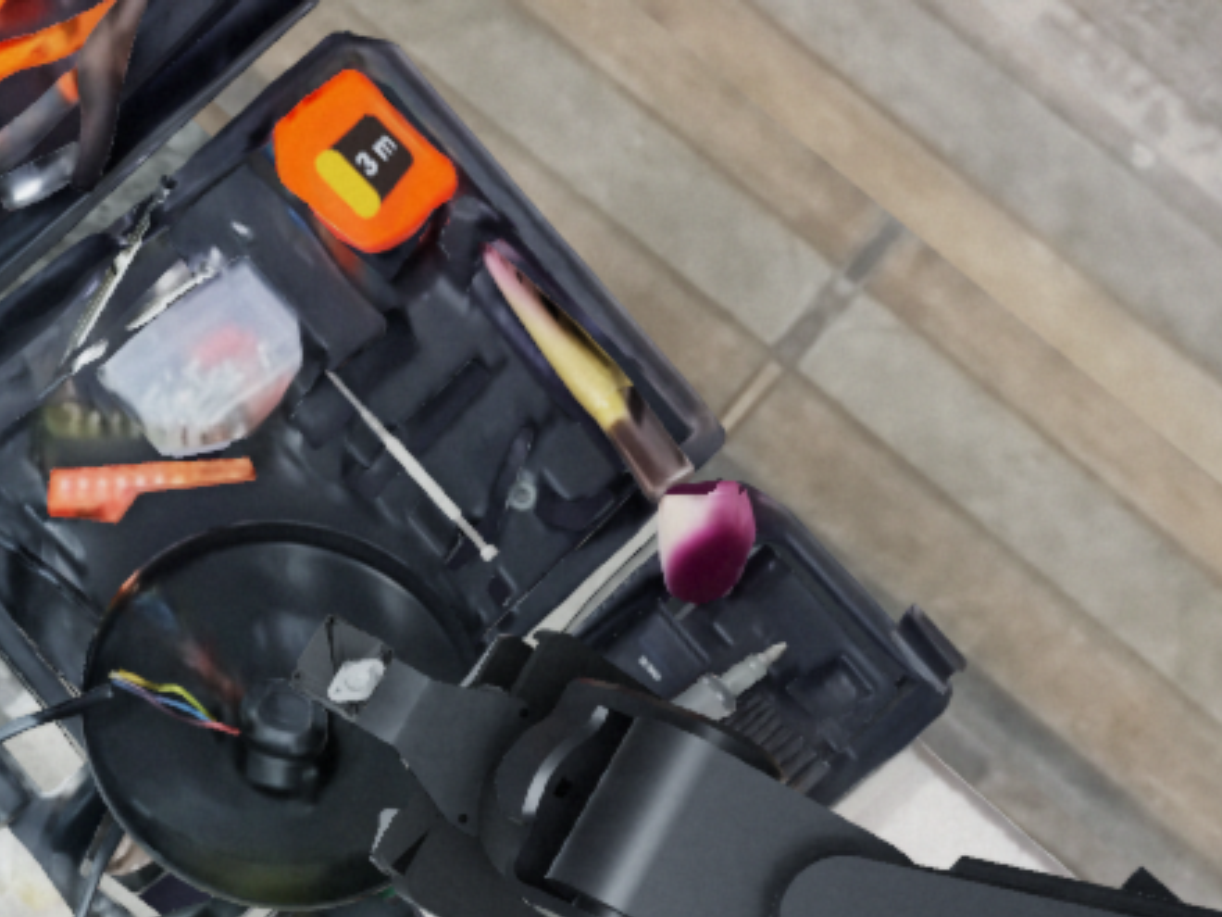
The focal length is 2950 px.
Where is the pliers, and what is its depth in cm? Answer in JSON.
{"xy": [65, 168], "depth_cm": 119.5}
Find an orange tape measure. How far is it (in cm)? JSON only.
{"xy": [381, 207], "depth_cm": 121.1}
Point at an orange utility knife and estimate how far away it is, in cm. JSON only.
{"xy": [95, 487], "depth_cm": 118.5}
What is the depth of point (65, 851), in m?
1.158
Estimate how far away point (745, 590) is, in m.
1.197
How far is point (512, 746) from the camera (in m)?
0.964
